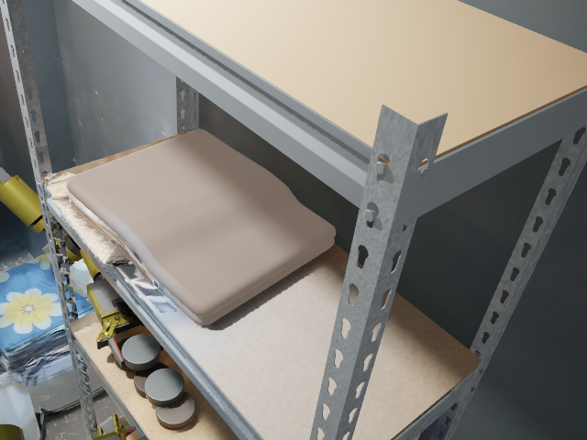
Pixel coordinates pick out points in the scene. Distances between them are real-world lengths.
Q: distance between the point at (134, 198) and the point at (322, 232)? Use a full sentence.
The segment joining the point at (134, 198) and the point at (322, 232) has a length of 318 millimetres.

Find the distance between the taupe rounded rectangular slab at pixel (249, 237) and the camera. Use a full sentence.
From the viewpoint of this photo, the taupe rounded rectangular slab at pixel (249, 237) is 987 millimetres away.

Is the point at (145, 227) less than 2000 millimetres from the camera? Write 1 for yes and 0 for no.
1

